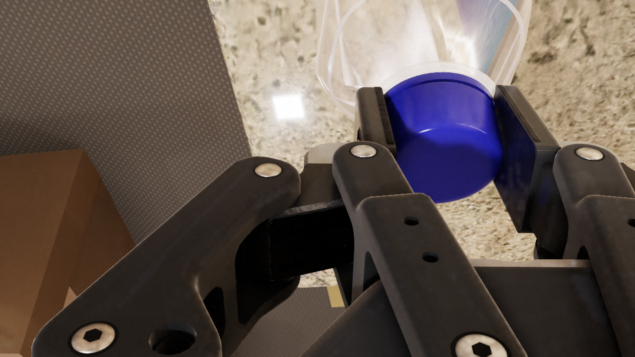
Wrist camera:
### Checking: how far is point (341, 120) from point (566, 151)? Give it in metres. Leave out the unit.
0.392

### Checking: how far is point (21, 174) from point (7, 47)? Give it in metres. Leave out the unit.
0.430

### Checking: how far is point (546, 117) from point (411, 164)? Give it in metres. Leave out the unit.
0.391

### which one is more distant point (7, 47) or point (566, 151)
point (7, 47)

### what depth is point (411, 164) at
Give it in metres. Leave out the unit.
0.156

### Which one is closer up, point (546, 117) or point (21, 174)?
point (546, 117)

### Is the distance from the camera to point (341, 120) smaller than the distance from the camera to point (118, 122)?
yes

